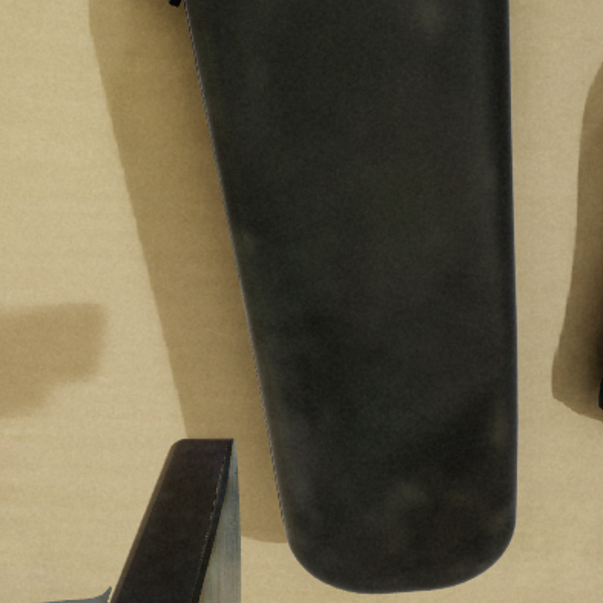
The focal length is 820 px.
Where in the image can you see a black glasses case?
[393,197]

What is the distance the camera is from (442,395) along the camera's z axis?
17.8 cm

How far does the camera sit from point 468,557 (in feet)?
0.679

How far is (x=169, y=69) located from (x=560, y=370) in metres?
0.129

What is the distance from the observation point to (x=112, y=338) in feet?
0.719

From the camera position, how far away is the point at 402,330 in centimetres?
16.9

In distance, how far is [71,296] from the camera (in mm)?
213

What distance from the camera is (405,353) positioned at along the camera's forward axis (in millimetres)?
172

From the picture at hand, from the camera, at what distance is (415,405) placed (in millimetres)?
180

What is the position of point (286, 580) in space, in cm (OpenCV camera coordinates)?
(-0.5, 8.8, 26.6)

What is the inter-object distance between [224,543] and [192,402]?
154 millimetres

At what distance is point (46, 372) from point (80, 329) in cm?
1.8

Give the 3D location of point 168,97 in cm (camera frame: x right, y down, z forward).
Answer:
(-3.0, -4.7, 18.4)

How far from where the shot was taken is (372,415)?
0.595 feet

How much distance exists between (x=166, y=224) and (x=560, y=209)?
97 mm
